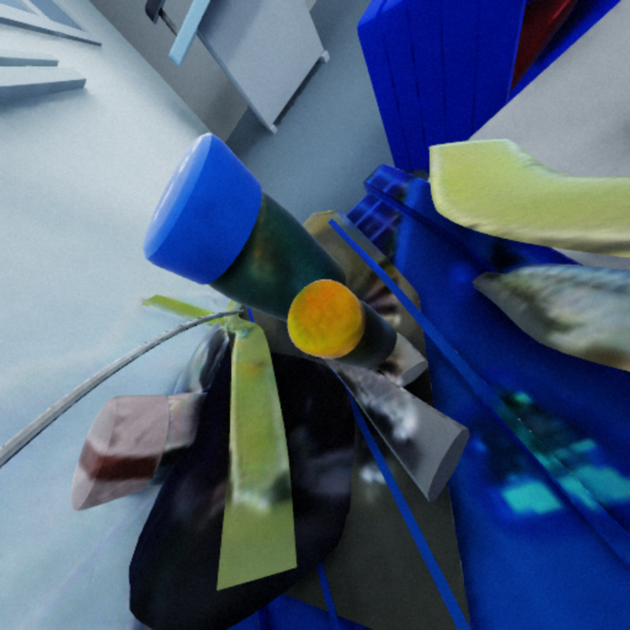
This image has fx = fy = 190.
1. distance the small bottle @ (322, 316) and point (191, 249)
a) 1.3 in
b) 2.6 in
b) 2.6 in
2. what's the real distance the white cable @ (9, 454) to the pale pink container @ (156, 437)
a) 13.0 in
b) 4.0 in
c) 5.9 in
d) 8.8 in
b) 4.0 in
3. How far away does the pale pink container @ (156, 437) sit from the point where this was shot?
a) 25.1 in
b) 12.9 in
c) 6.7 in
c) 6.7 in
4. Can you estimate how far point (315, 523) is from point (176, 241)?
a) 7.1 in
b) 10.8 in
a) 7.1 in
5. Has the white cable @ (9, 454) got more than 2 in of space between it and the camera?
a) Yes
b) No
a) Yes
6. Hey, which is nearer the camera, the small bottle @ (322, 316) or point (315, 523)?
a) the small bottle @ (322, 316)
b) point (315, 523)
a) the small bottle @ (322, 316)
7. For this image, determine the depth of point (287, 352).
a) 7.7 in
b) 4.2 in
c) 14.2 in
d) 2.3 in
a) 7.7 in
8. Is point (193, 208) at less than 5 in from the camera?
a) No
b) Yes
b) Yes
